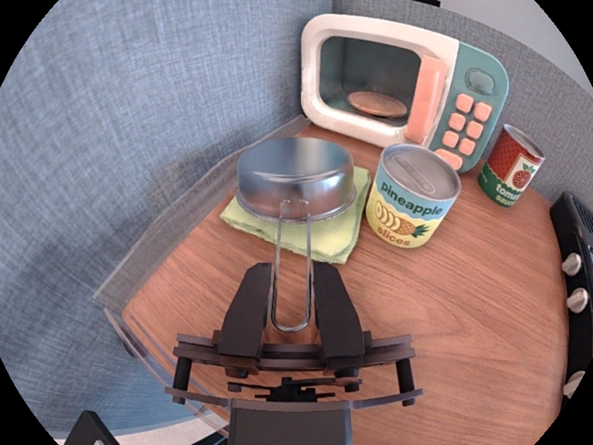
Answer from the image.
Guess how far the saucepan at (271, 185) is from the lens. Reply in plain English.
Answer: Seen from the camera, the saucepan at (271, 185) lies at a depth of 13.3 cm.
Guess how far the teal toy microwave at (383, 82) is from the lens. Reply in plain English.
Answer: Seen from the camera, the teal toy microwave at (383, 82) lies at a depth of 19.8 cm.
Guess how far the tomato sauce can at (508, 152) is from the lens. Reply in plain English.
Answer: Seen from the camera, the tomato sauce can at (508, 152) lies at a depth of 15.7 cm.
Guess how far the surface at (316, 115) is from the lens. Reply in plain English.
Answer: Seen from the camera, the surface at (316, 115) lies at a depth of 26.8 cm.
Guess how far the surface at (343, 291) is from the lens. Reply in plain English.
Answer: Seen from the camera, the surface at (343, 291) lies at a depth of 8.9 cm.
